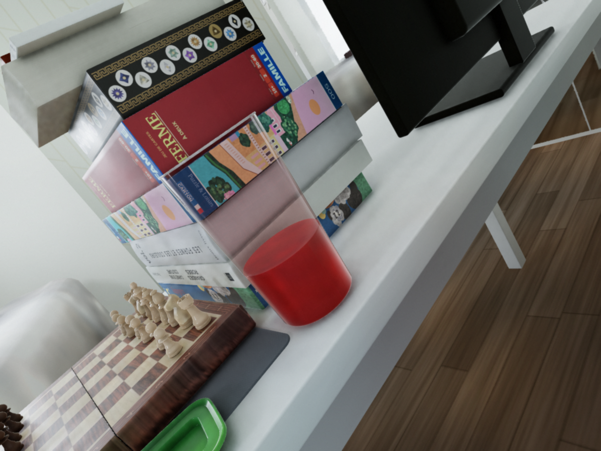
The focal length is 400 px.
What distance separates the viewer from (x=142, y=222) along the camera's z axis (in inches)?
19.74

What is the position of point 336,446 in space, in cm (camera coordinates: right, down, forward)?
(2.9, 17.8, 32.4)

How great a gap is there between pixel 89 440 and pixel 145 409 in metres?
0.053

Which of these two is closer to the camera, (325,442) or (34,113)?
(325,442)

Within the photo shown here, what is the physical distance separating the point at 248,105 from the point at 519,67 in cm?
40.1

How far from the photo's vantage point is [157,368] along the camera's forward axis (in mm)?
367

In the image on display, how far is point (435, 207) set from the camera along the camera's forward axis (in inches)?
15.08

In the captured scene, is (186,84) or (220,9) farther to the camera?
(220,9)

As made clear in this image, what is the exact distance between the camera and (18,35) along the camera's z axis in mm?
337

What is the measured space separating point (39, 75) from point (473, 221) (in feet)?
1.538

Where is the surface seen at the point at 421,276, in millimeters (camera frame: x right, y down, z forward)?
(123, 51, 406)

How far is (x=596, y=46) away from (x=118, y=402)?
3.525 feet

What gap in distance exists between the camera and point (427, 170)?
473 millimetres

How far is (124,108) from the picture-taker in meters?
0.366

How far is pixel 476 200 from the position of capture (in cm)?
47.7

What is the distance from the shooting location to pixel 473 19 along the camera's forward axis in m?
0.487

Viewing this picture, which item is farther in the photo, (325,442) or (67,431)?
(67,431)
